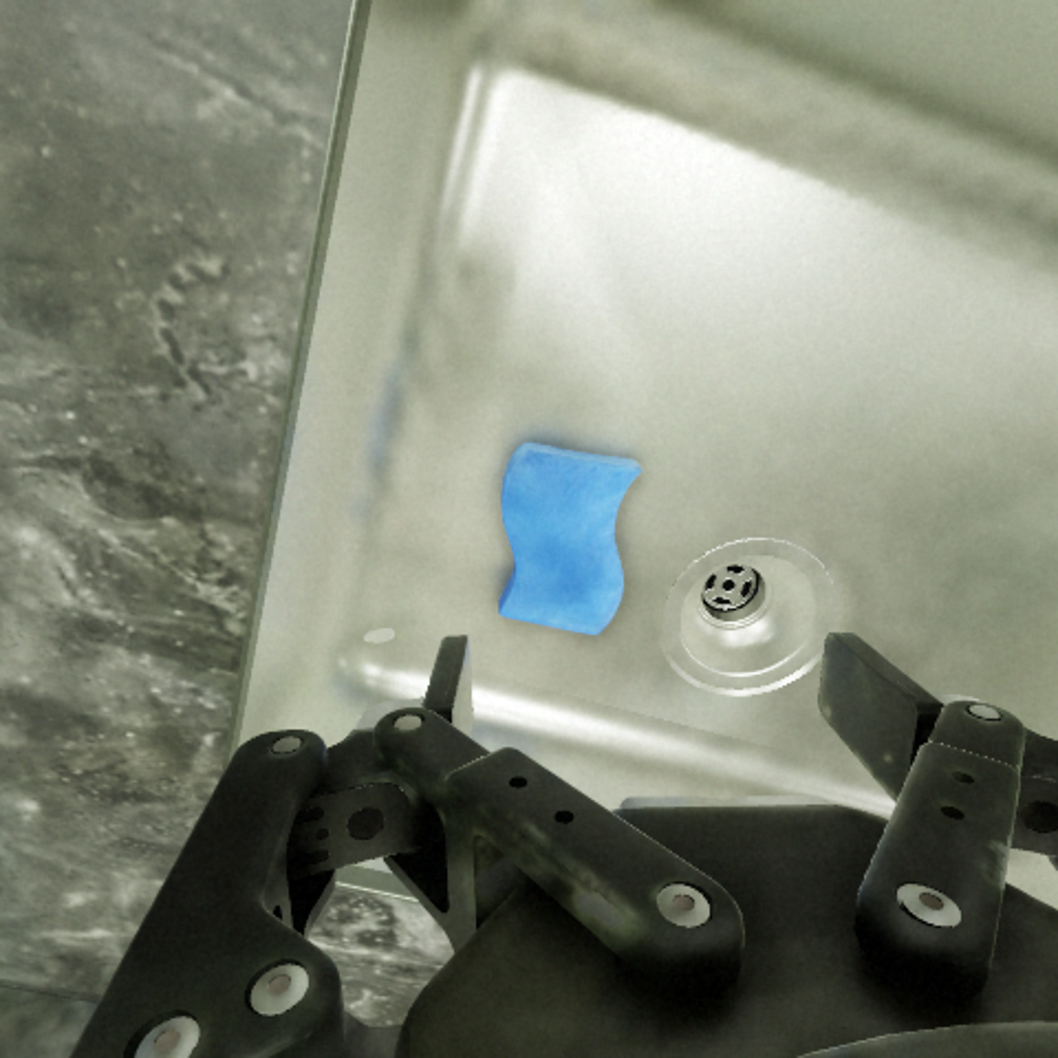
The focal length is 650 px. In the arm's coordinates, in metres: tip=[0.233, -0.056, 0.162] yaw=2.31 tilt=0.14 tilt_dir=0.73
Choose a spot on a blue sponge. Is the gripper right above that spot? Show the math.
Blue sponge: pixel (587, 594)
Going straight down, the gripper lands at: (577, 438)
Error right in the image ≈ 0.007 m
Error up in the image ≈ -0.090 m
Image right, in the arm's axes = (cos(yaw), sin(yaw)) = (cos(2.31), sin(2.31)) = (-0.674, 0.739)
Image up, in the arm's axes = (-sin(yaw), cos(yaw)) = (-0.739, -0.674)
Move = error right × image right + error up × image up = 0.007 × (-0.674, 0.739) + (-0.090) × (-0.739, -0.674) = (0.062, 0.066) m
Target = tip + move = (0.233, -0.056) + (0.062, 0.066) = (0.295, 0.010) m
Length of the move = √(0.062² + 0.066²) = 0.091 m
Lined up (within 0.02 m)? 0.091 ≥ 0.02, so no
